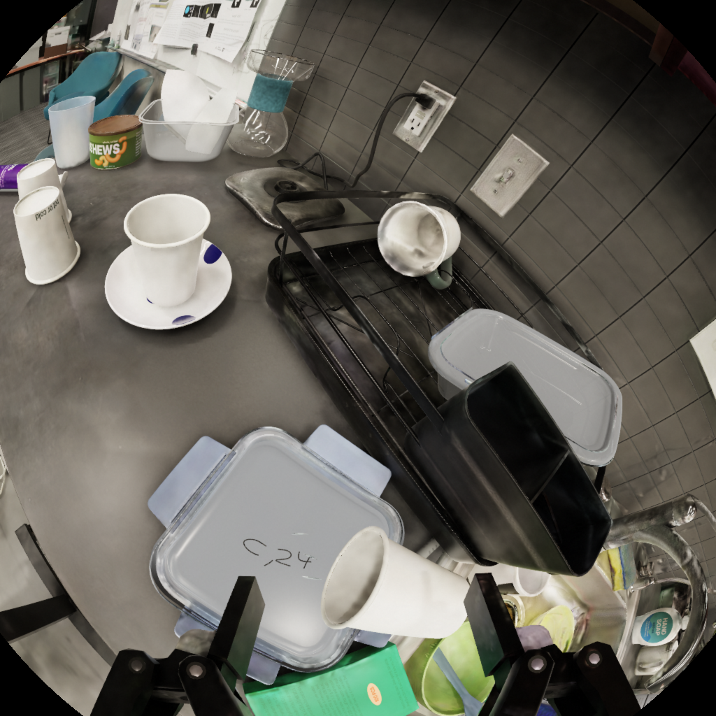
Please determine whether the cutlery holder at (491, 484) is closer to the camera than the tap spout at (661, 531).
yes
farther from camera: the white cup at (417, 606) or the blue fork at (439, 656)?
the blue fork
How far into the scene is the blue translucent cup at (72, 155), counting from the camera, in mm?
287mm
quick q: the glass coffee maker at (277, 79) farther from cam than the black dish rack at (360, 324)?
yes
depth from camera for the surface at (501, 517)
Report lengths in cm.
16.8cm
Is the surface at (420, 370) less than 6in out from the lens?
no
